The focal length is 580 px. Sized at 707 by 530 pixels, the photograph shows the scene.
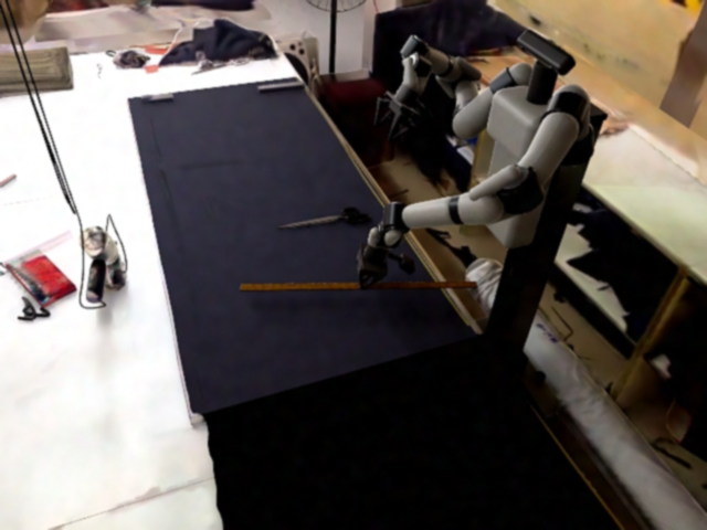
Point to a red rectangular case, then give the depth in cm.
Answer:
(39,278), 160.4 cm

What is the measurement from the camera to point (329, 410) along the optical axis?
1314mm

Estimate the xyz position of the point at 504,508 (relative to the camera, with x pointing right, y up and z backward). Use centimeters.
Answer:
(30.5, -49.2, -118.2)

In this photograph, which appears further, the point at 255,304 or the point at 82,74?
the point at 82,74

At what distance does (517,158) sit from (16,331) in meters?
1.336

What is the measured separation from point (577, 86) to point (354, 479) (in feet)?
3.142

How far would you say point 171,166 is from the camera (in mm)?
2029

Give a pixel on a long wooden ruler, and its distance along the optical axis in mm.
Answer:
(313, 286), 1519 mm

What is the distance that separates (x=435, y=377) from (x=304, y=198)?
79.7 centimetres

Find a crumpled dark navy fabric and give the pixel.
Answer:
(240,40)

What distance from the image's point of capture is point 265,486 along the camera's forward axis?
1187mm

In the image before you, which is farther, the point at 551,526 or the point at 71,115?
the point at 71,115

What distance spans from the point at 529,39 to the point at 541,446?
3.059 feet

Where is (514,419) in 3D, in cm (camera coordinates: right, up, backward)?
(36.5, -35.0, -132.9)

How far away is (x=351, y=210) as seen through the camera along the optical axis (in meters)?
1.868

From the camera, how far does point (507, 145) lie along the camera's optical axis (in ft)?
4.800

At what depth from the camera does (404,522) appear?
115.3 centimetres

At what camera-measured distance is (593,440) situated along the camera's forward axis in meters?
2.016

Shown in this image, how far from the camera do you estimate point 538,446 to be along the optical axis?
1.286 meters

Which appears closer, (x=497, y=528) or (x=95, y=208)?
(x=497, y=528)
